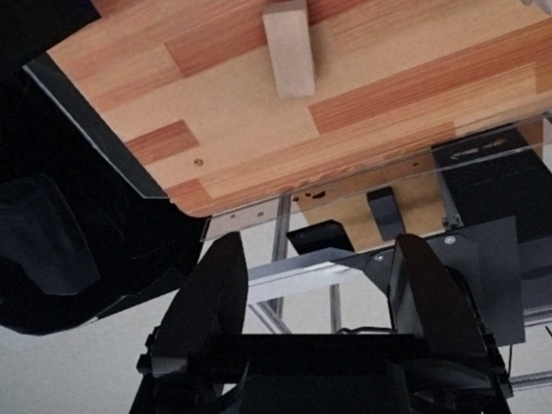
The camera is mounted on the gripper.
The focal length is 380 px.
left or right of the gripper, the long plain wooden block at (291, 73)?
Confirmed: left.
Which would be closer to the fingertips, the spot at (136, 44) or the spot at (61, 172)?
The spot at (136, 44) — that one's closer.
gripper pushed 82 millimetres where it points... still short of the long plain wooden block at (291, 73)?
yes
